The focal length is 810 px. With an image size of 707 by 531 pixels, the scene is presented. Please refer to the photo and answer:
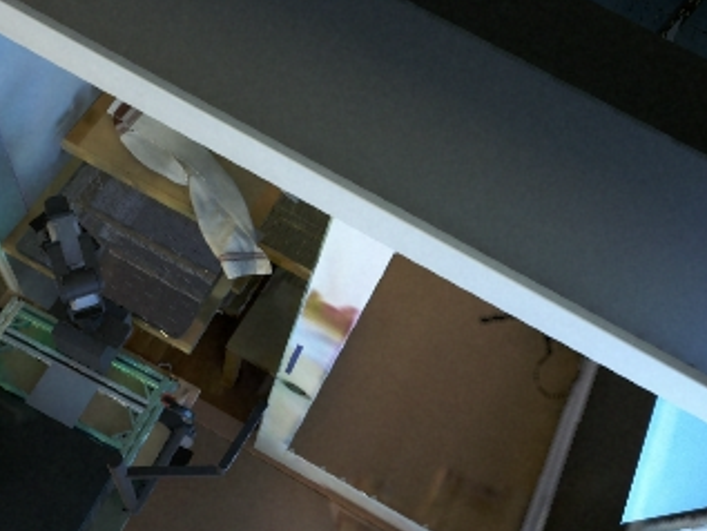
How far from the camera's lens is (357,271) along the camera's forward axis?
54.40 inches

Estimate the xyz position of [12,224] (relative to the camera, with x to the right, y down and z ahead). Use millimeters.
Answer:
(-941, -114, 2182)

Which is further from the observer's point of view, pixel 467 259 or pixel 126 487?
pixel 126 487

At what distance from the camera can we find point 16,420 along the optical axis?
1912 mm

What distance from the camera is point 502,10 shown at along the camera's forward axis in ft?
2.600

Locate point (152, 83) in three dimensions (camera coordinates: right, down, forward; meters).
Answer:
(-0.279, -0.252, 1.094)

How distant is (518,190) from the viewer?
3.088ft

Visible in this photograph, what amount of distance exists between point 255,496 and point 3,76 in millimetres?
1738

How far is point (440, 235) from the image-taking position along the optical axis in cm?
108.6

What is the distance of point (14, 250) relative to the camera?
2178mm

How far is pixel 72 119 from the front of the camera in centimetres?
230.1

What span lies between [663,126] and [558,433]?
922 mm

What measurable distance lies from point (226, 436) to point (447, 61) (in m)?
2.389

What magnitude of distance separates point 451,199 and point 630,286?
0.239 m

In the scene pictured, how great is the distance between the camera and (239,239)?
7.036 ft
